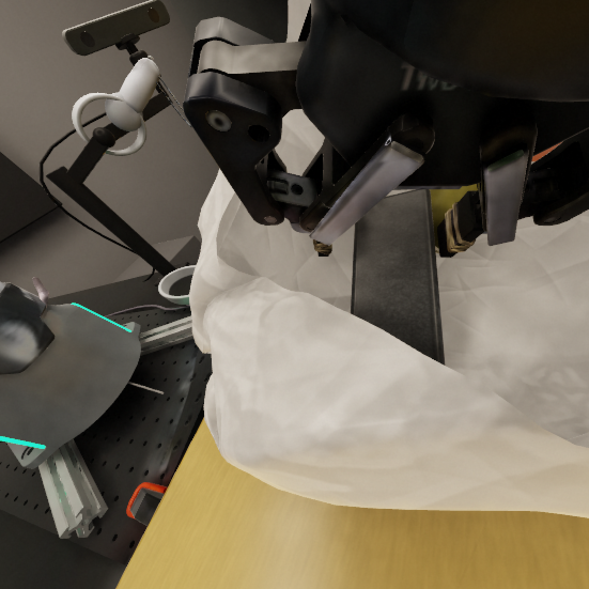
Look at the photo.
| lateral and vertical fingertip move to the point at [79, 385] | Left by 311 mm, then down by 103 mm. |
| TCP to the point at [188, 575] along tool axis | 6 mm. |
| lateral gap from the fingertips to the point at [188, 575] | Left by 112 mm. |
| the point at [79, 385] forward separation from the gripper tips along the approach axis | 125 mm. |
